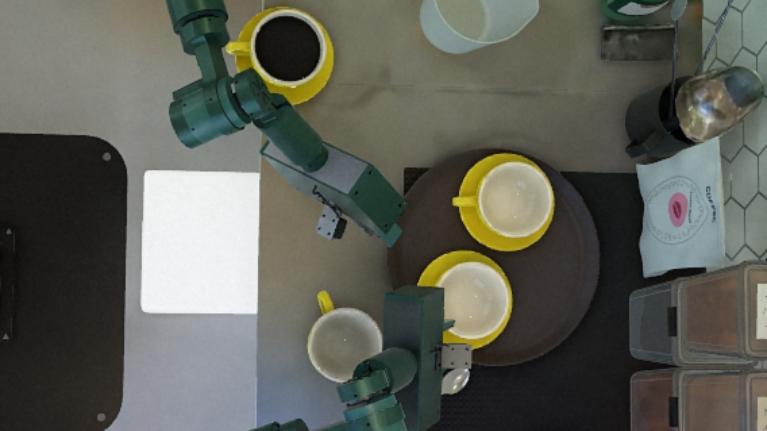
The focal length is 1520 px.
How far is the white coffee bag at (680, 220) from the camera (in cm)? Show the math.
Actual size ≈ 14.2 cm
Opposite edges: (678, 152), (683, 267)
Size in pixels = √((683 − 678)² + (267 − 152)²) = 115 px
Distance from the camera = focal length × actual size ÷ size in pixels = 1520 × 14.2 ÷ 115 = 187.7 cm
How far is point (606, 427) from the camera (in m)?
1.96
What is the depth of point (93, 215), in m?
2.34
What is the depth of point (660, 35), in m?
2.01
